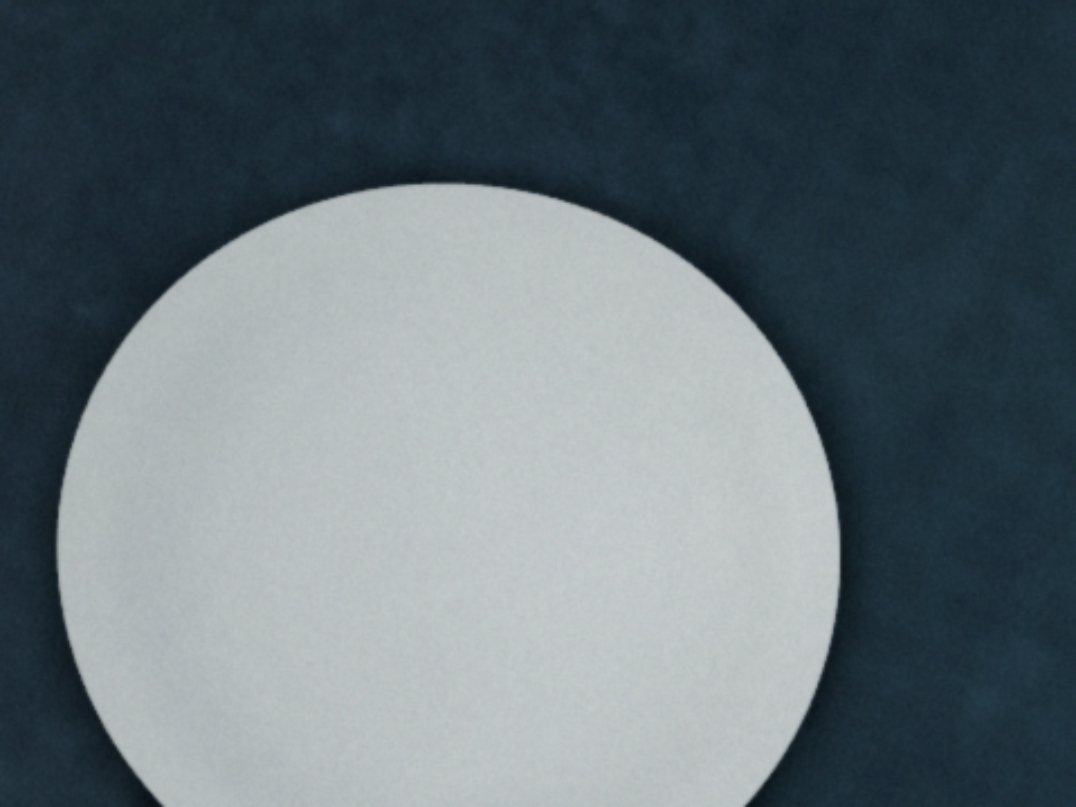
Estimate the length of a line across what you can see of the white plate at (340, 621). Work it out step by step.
True size ≈ 20.7 cm
Edges: (61, 496), (835, 496)
Size in pixels = 835 - 61 = 774 px
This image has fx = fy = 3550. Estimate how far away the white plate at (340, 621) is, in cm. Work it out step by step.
Depth = focal length × true size / size in pixels = 3550 × 20.7 / 774 = 94.9 cm
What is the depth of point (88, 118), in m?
0.984
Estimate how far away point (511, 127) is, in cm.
99.8
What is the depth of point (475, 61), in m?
1.003
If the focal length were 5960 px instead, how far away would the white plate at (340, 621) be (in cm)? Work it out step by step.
Depth = focal length × true size / size in pixels = 5960 × 20.7 / 774 = 159.4 cm
